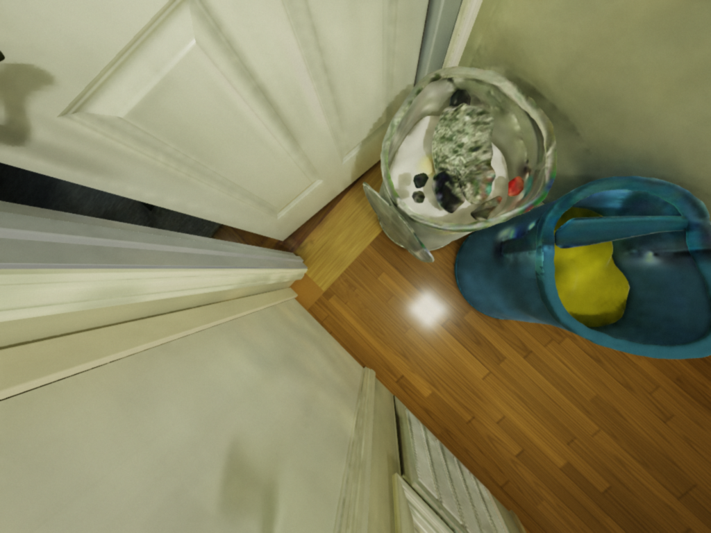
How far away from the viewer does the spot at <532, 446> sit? Around 983 mm.
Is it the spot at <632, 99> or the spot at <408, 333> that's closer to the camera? The spot at <632, 99> is closer to the camera.
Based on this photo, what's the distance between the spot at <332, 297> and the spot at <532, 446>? Around 1152 mm, point to point.
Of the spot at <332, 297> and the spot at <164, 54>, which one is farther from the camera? The spot at <332, 297> sits farther back.
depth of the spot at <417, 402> Its depth is about 1044 mm.
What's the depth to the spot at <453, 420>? Approximately 1024 mm.
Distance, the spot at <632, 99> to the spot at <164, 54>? It's about 888 mm.
